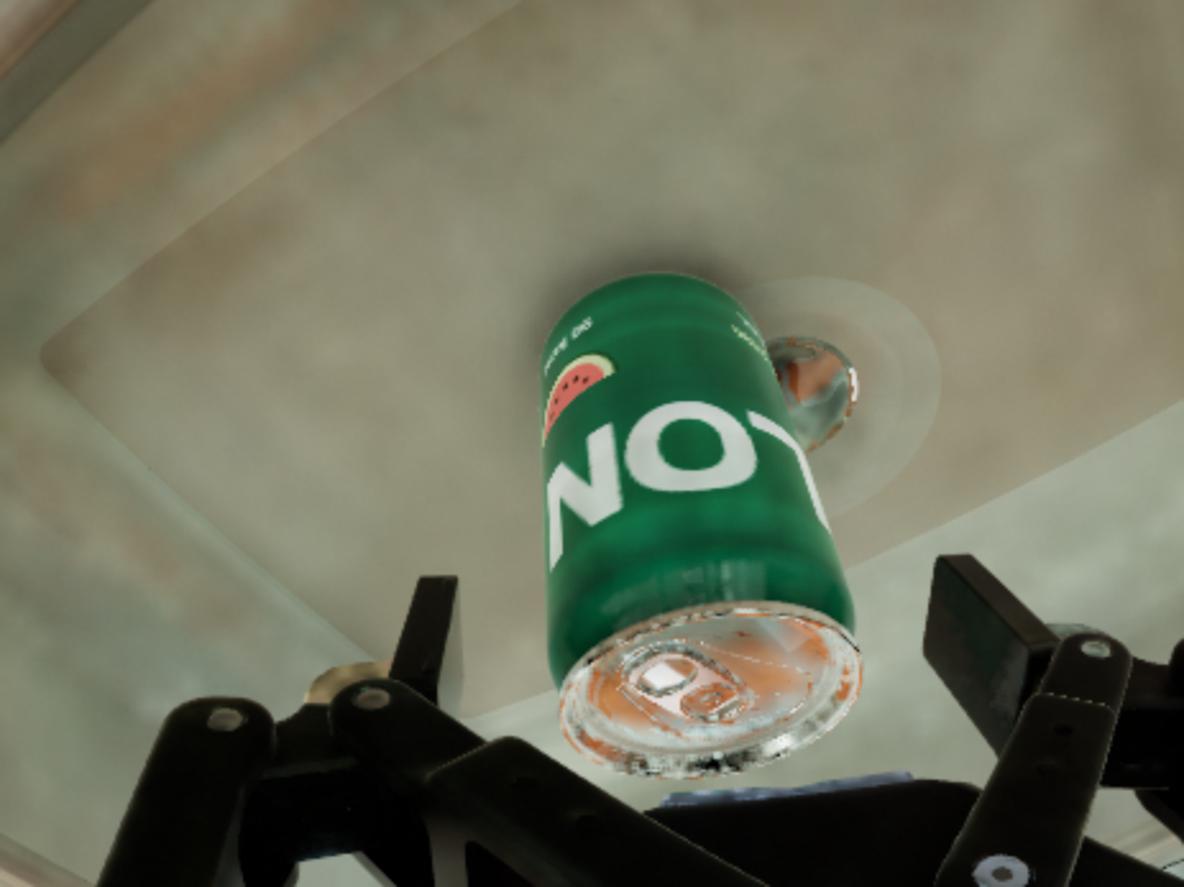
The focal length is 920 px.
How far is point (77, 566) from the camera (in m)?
0.254
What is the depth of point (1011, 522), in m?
0.272
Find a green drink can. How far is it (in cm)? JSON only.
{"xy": [699, 540], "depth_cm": 14.3}
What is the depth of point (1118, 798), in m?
0.214
